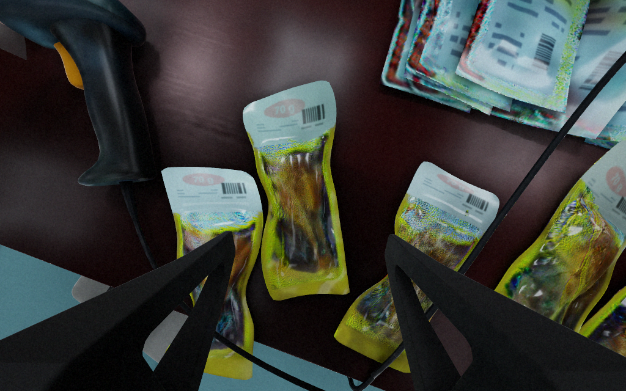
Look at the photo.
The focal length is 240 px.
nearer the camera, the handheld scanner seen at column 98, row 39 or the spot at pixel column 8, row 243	handheld scanner seen at column 98, row 39
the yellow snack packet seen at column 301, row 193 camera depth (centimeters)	19
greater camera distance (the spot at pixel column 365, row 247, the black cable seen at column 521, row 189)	spot at pixel column 365, row 247
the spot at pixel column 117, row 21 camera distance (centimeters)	18
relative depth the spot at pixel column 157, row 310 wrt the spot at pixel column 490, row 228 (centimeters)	-10
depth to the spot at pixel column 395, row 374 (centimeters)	20
